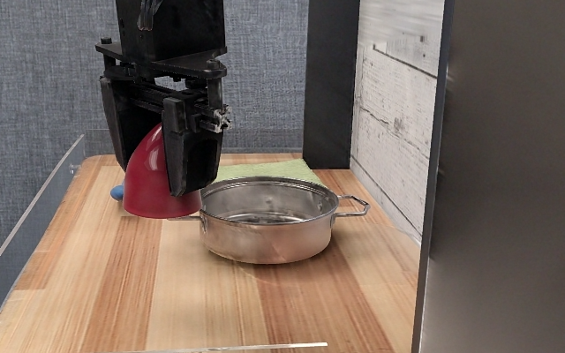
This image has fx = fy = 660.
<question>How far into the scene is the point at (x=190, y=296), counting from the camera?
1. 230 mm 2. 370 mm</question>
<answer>2</answer>
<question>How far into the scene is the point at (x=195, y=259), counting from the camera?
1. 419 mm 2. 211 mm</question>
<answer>1</answer>
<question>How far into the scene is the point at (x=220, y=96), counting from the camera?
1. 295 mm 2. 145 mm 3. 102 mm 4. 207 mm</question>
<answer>1</answer>
